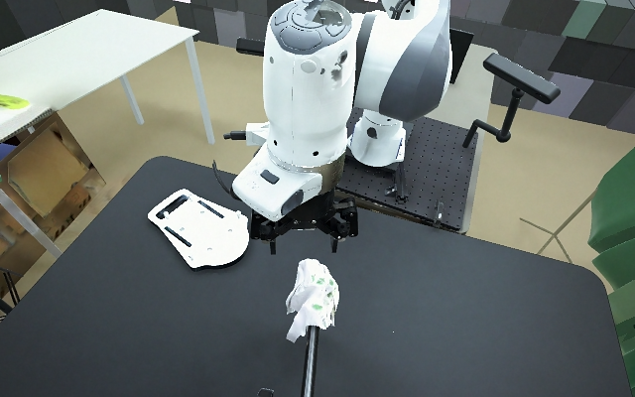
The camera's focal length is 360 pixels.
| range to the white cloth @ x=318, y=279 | 0.595 m |
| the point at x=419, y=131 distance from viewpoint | 1.268 m |
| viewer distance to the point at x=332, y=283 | 0.614 m |
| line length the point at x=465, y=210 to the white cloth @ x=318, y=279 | 0.641 m |
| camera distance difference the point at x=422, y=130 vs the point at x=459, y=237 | 0.293 m |
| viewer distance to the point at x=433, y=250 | 0.948 m |
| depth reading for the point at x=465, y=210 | 1.058 m |
